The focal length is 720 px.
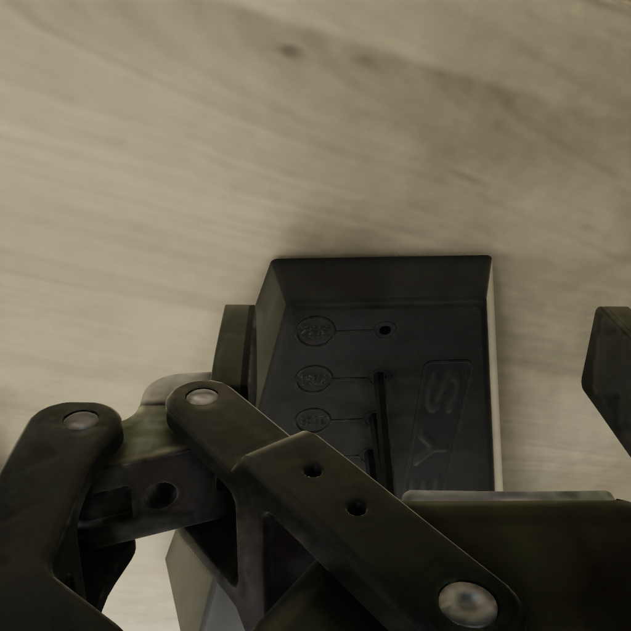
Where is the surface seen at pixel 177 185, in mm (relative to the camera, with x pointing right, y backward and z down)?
(-31, -163, -29)

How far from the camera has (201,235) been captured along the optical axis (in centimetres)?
17.5

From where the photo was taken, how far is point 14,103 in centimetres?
14.4

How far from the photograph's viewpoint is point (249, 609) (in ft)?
0.350

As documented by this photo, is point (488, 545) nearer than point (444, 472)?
Yes

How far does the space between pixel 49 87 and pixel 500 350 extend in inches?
5.65

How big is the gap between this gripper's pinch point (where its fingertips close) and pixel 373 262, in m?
0.021

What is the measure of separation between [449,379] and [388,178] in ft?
0.194

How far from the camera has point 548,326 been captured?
0.211 meters

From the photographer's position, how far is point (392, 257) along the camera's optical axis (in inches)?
7.21

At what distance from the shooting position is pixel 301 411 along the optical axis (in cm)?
19.8

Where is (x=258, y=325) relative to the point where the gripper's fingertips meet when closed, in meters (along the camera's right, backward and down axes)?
(-0.040, -0.020, 0.000)

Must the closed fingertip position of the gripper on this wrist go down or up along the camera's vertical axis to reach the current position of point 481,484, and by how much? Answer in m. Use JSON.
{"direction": "down", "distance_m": 0.050}

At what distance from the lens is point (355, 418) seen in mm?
201

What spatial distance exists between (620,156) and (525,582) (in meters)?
0.112

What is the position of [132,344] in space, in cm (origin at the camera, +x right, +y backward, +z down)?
(-5.2, -20.6, 0.8)

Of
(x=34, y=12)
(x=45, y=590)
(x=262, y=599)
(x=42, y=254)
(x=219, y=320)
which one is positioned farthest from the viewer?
(x=219, y=320)

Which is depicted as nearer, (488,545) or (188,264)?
(488,545)

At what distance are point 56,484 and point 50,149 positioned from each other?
8.4 centimetres

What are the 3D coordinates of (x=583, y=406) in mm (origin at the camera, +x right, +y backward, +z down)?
(91, -246, 31)

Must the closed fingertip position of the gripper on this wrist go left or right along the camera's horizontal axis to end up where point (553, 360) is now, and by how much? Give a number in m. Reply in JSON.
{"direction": "right", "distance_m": 0.050}

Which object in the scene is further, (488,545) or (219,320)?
(219,320)

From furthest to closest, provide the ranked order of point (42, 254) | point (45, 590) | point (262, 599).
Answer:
point (42, 254)
point (262, 599)
point (45, 590)

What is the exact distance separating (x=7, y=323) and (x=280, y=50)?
0.109 m

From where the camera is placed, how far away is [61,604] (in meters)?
0.078

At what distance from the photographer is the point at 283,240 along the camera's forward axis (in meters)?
0.178

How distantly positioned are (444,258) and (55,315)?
0.104 metres
